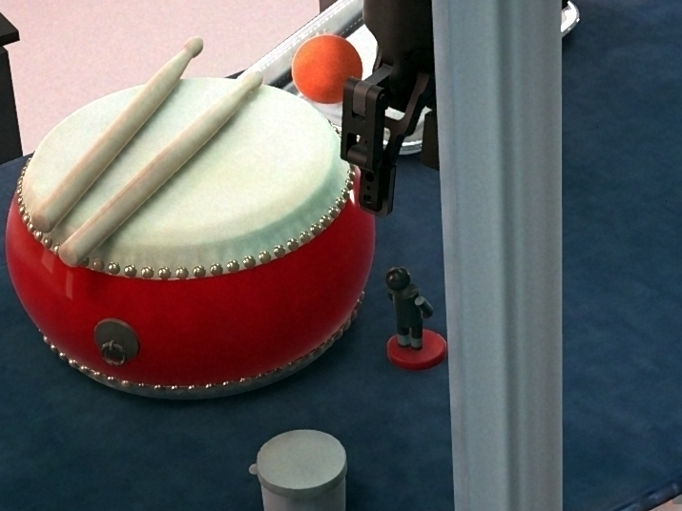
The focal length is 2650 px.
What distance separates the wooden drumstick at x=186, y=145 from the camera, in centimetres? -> 174 centimetres
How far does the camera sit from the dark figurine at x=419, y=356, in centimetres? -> 176 centimetres
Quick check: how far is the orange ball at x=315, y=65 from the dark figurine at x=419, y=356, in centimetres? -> 33 centimetres
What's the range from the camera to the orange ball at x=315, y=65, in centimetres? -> 200 centimetres
